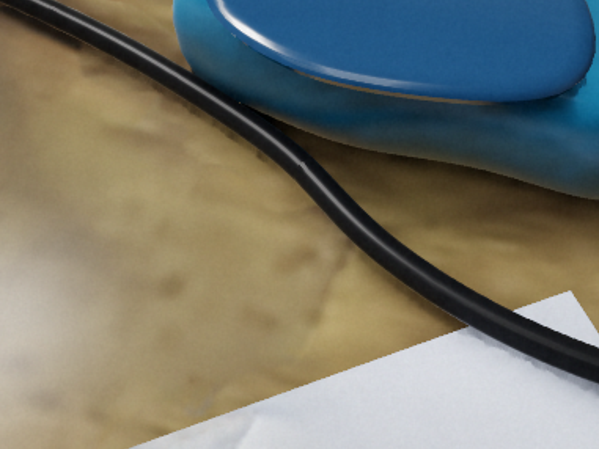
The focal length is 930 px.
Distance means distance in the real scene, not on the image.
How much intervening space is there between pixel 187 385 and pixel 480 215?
0.06 metres

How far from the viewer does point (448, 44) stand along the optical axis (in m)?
0.16

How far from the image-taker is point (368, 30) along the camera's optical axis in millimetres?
161

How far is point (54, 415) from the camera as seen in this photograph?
0.512ft

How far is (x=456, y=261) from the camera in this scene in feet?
0.54

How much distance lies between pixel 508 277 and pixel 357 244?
2.7 centimetres

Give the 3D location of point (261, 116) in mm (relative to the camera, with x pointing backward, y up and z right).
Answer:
(-191, 22, -7)

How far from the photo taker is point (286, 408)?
5.85 inches

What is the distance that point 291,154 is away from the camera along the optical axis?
175 mm

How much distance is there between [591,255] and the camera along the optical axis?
162mm

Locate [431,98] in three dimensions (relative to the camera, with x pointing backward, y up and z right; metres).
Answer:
(-0.153, 0.021, 0.022)

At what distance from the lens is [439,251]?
0.17 metres

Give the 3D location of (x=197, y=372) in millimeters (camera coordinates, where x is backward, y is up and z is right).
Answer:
(-158, -25, -17)

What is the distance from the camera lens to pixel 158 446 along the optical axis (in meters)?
0.15
